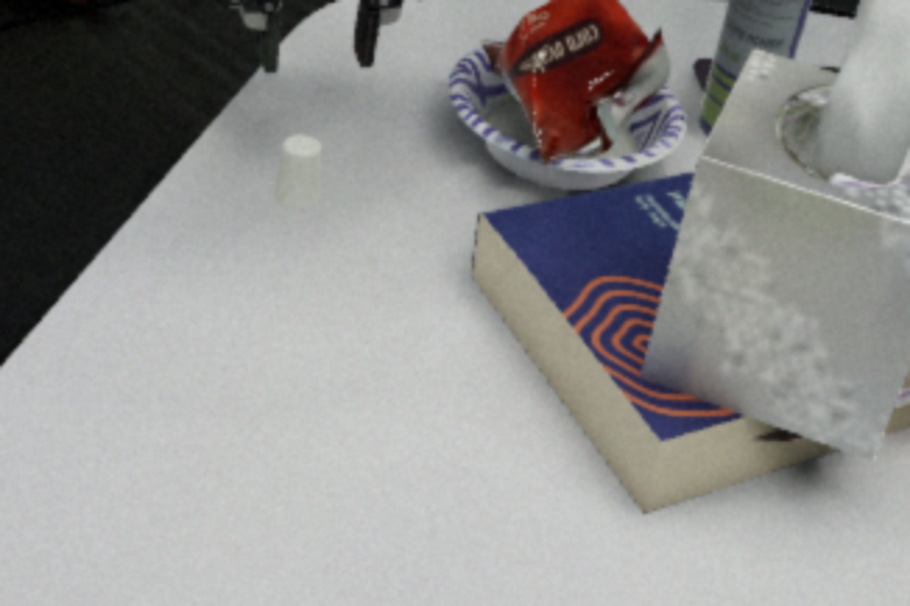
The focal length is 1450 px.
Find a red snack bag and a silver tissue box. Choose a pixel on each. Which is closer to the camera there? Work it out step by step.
Red snack bag: pixel (570, 71), depth: about 86.1 cm
Silver tissue box: pixel (824, 289), depth: about 63.1 cm
Depths: 63.1 < 86.1
Closer: silver tissue box
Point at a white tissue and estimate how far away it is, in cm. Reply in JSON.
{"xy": [891, 46], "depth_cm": 60.5}
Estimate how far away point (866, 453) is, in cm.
66.4
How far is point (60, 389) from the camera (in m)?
0.690
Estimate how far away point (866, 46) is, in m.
0.607
